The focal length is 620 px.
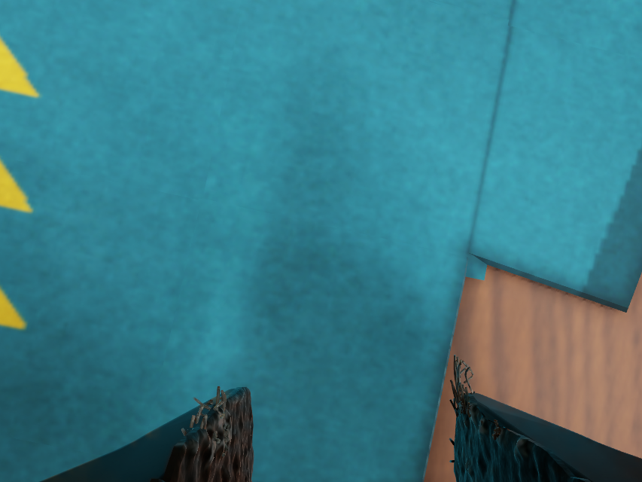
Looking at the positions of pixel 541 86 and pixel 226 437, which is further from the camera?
pixel 541 86

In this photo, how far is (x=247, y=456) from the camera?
8.9cm

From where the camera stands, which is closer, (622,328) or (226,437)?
(226,437)

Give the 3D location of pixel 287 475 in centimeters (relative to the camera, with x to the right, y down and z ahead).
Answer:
(-0.9, 6.3, 16.6)

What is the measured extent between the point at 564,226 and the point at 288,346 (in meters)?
0.086

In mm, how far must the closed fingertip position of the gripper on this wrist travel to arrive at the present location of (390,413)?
74

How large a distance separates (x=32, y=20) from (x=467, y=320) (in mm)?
144

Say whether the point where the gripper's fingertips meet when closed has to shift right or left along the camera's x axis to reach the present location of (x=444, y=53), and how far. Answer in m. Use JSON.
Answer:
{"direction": "right", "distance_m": 0.030}

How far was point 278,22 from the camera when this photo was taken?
171 millimetres

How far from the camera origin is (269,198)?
6.66 inches

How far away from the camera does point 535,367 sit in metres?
0.180

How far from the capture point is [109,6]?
16.7 cm

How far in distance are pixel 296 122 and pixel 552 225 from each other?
79 mm

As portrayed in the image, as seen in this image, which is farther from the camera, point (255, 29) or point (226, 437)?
point (255, 29)

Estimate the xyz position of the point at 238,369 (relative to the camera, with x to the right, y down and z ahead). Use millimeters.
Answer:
(-22, 34, 166)

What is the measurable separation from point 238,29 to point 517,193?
0.296 ft

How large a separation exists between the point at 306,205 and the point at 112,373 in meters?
0.067

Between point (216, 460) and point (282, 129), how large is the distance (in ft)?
0.380

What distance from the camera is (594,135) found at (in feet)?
0.589

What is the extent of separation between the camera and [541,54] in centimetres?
17.9

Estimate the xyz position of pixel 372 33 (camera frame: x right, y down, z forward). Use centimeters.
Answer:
(1.5, -5.8, 17.4)

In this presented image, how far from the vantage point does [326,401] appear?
0.552 feet

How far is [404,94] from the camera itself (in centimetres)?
17.4

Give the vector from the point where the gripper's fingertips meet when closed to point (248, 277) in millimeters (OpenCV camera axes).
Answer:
(-25, -20, 68)

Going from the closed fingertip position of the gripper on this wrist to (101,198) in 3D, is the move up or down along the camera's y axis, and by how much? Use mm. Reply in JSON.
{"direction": "up", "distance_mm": 41}
